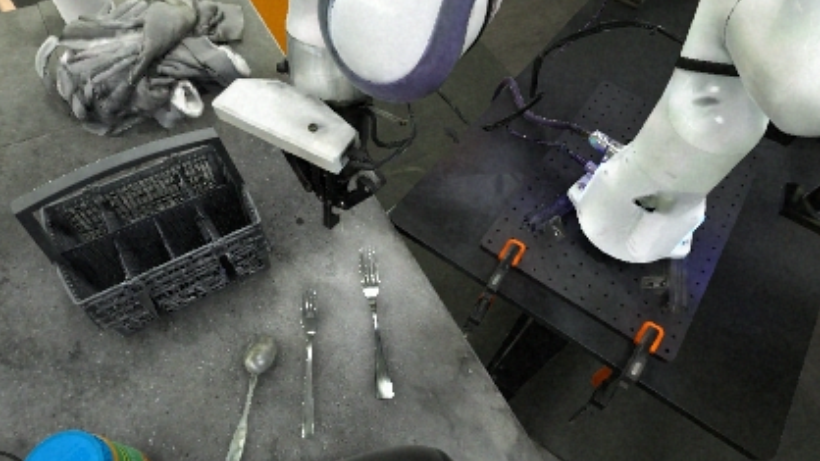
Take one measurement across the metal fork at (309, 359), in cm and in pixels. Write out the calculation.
Real span ≈ 16.1 cm
Edges: (309, 309), (309, 437)
Span in the image = 437 - 309 = 128 px
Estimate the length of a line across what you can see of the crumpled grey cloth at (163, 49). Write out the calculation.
Real span ≈ 38.0 cm
Edges: (64, 113), (234, 5)
Span in the image = √((234 - 64)² + (113 - 5)²) = 201 px
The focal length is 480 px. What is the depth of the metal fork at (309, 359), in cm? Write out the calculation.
Distance from the camera = focal length × real span / span in the image = 480 × 16.1 / 128 = 60.4 cm
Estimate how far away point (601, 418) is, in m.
1.57
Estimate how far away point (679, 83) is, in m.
0.51
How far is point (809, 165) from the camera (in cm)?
84.4
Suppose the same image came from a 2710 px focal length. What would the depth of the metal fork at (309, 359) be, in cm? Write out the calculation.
Distance from the camera = focal length × real span / span in the image = 2710 × 16.1 / 128 = 340.9 cm
